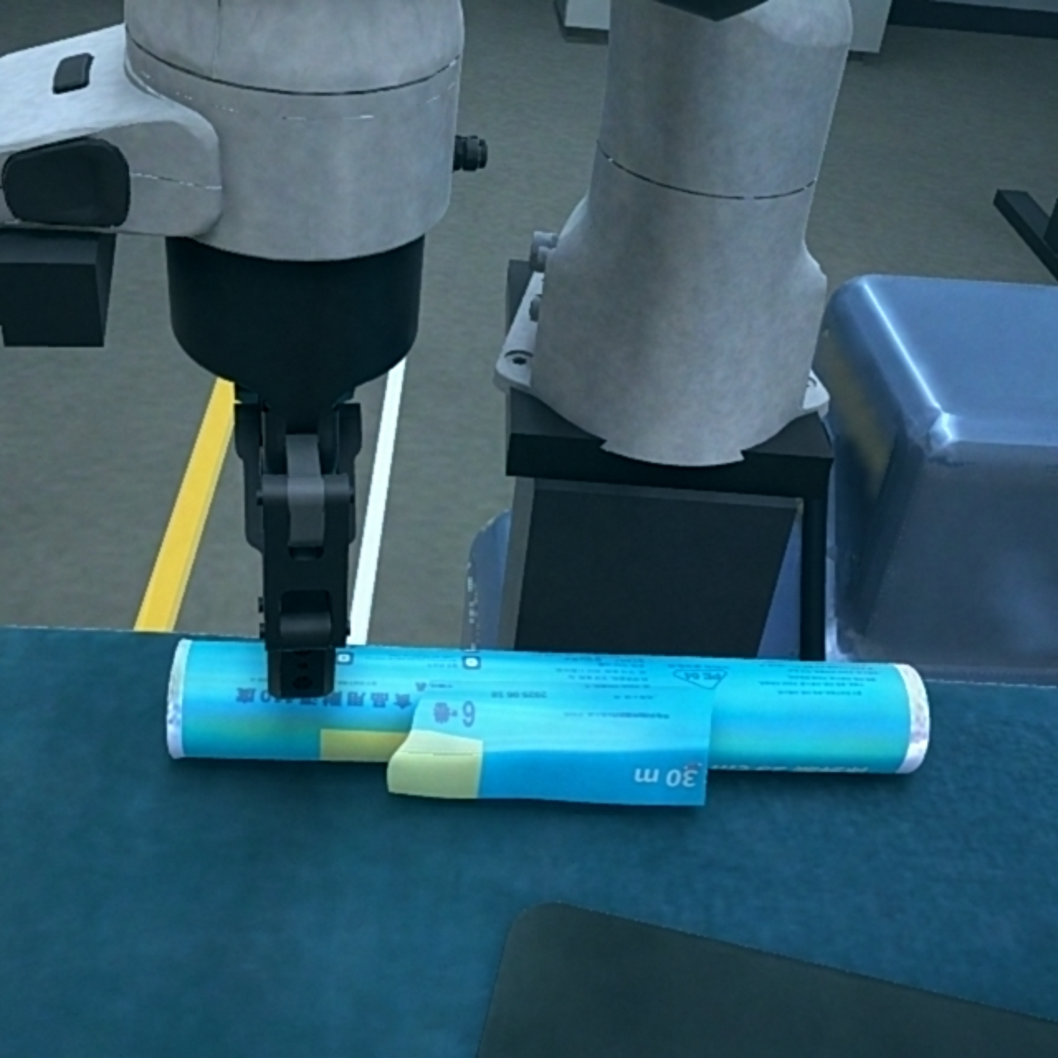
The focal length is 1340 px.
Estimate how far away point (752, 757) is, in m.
0.526
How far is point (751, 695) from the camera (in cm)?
52.3
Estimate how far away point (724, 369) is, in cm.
67.1
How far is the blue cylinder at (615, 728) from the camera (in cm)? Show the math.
Real span ≈ 29.4 cm
Edges: (167, 714), (928, 739)
Span in pixels = √((928 - 167)² + (739 - 714)²) = 761 px
Distance from the camera = focal length · real span / span in pixels = 1340 · 29.4 / 761 = 51.8 cm
